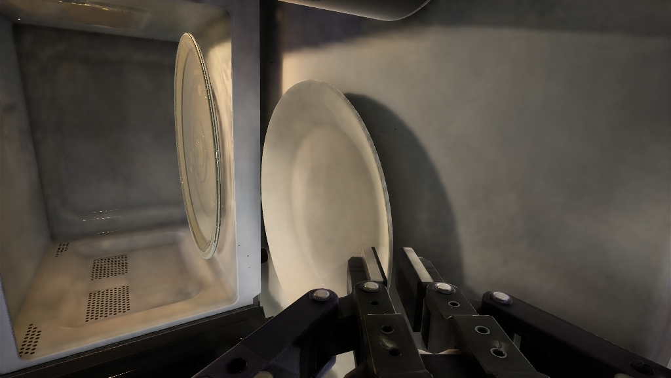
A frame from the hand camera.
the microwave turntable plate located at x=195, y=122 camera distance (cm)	41.6
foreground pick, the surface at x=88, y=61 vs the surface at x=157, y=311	surface at x=157, y=311
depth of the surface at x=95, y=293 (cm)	38.3
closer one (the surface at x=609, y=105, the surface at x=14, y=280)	surface at x=609, y=105
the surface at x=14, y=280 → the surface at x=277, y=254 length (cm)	24.8
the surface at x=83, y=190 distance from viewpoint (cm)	48.8
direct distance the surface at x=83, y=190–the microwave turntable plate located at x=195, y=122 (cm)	22.4
